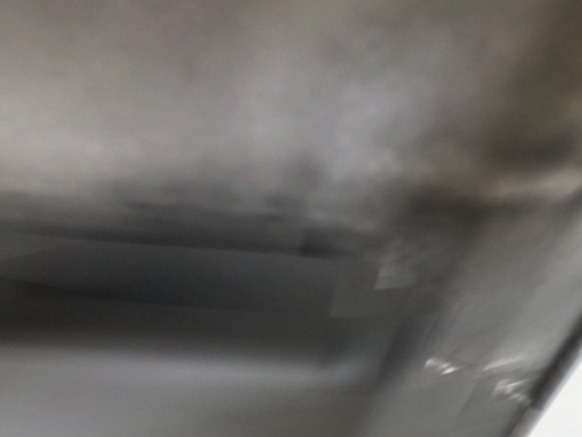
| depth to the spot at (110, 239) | 0.248 m |
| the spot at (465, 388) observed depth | 0.361 m |
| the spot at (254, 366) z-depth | 0.303 m |
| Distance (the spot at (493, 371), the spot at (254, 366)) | 0.135 m |
